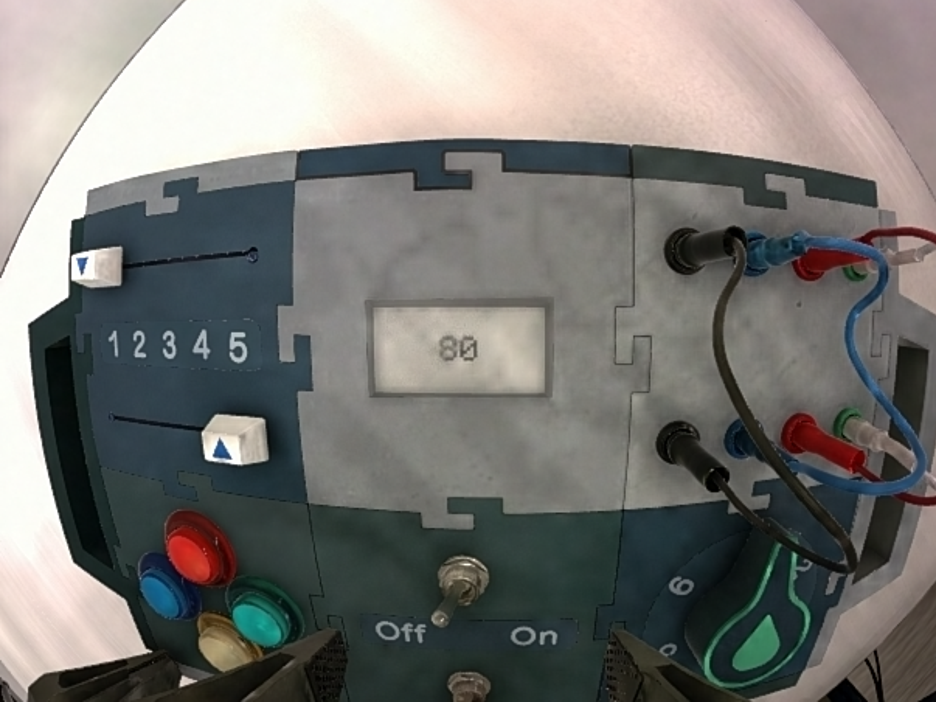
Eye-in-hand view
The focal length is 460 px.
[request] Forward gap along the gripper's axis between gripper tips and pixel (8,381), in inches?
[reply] 5.2 inches
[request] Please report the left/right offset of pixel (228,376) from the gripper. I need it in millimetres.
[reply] Left by 80 millimetres
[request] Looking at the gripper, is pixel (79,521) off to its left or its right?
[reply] Left
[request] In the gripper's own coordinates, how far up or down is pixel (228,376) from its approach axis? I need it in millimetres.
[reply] Up by 63 millimetres
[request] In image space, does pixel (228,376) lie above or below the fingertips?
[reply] Above
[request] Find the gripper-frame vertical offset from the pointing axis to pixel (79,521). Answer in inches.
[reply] Down by 0.5 inches
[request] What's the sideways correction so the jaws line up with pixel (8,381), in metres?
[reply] Left by 0.391 metres
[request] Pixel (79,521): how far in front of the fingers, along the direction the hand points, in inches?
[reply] 1.7 inches
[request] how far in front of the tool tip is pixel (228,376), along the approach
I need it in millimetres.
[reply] 40 millimetres
